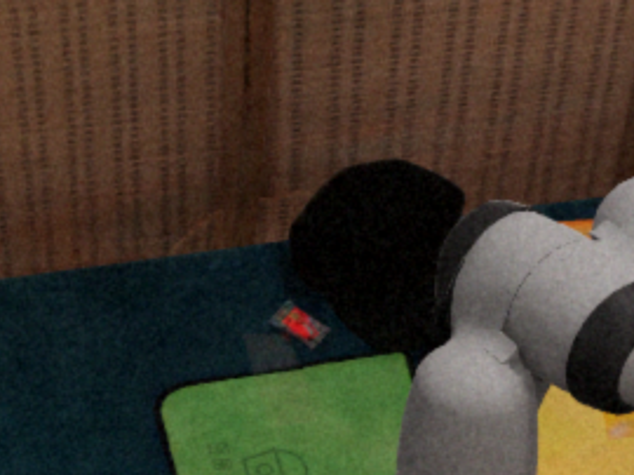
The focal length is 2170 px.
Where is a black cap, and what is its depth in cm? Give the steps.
Position in the image: (369, 250)
Edges: (360, 338), (385, 159)
Size in the image = sqrt((385 - 360)**2 + (338 - 159)**2) = 181 px
Real size ~ 21.2 cm
Depth = focal length * real size / size in the image = 2170 * 21.2 / 181 = 254.2 cm
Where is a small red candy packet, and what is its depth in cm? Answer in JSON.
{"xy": [292, 316], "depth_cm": 251.3}
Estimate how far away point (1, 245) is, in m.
2.958
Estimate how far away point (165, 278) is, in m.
2.572
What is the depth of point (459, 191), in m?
2.543
